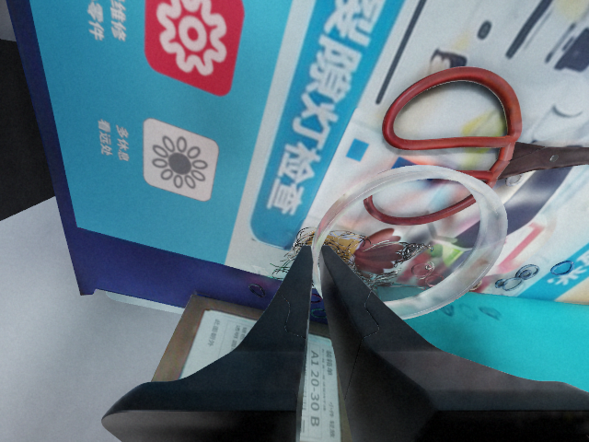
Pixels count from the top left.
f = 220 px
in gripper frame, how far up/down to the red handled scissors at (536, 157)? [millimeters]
30 mm up
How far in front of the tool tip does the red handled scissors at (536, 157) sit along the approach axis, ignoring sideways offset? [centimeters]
About 5.9 cm
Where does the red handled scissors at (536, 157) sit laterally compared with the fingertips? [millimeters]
146 mm to the right
